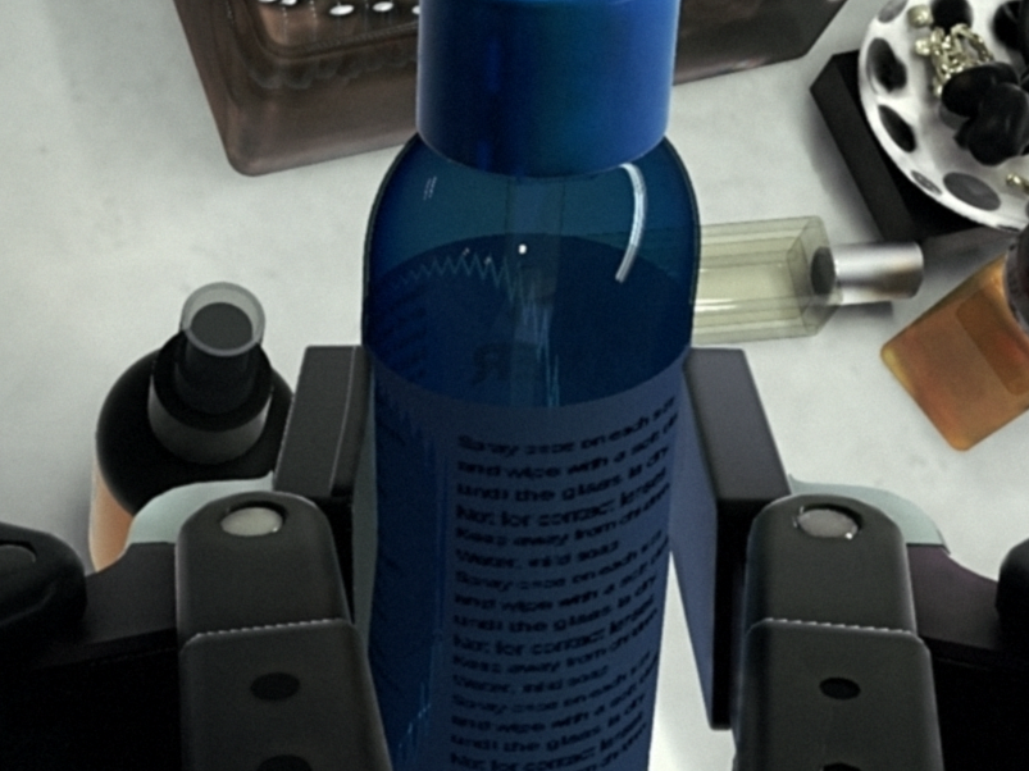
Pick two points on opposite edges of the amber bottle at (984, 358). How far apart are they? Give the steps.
True span ≈ 4.0 cm
Opposite edges: (939, 300), (1026, 411)
Span in the image = √((1026 − 939)² + (411 − 300)²) = 141 px
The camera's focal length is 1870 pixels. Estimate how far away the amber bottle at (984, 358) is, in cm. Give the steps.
Distance from the camera = focal length × true span ÷ span in the image = 1870 × 4.0 ÷ 141 = 53.0 cm
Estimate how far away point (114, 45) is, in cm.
57.0
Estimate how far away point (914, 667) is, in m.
0.117
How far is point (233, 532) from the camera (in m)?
0.142
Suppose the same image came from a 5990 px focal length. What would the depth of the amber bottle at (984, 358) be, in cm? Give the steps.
Distance from the camera = focal length × true span ÷ span in the image = 5990 × 4.0 ÷ 141 = 169.9 cm
